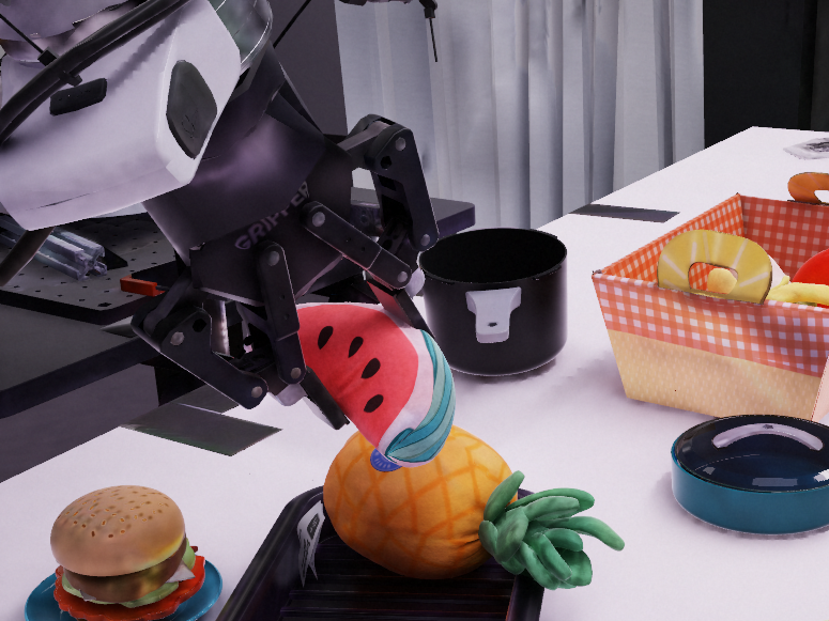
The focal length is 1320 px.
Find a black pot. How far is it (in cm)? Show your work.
Location: (475, 286)
Edge pixels: (424, 303), (567, 298)
Span in the image = sqrt((567 - 424)**2 + (303 - 298)**2) = 143 px
Real span ~ 10.8 cm
Depth = focal length * real span / span in the image = 1320 * 10.8 / 143 = 99.7 cm
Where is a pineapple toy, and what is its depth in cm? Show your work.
Location: (475, 503)
Edge pixels: (439, 579), (502, 457)
Span in the image = sqrt((502 - 439)**2 + (579 - 457)**2) = 137 px
Real span ~ 7.1 cm
Depth = focal length * real span / span in the image = 1320 * 7.1 / 137 = 68.4 cm
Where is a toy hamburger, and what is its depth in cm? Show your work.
Location: (107, 572)
Edge pixels: (55, 560), (196, 551)
Span in the image = sqrt((196 - 55)**2 + (560 - 551)**2) = 141 px
Real span ~ 7.4 cm
Depth = focal length * real span / span in the image = 1320 * 7.4 / 141 = 69.3 cm
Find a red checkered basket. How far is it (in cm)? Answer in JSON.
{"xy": [802, 378], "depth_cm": 86.5}
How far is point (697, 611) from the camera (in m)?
0.684
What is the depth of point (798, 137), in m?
1.849
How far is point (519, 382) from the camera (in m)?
0.994
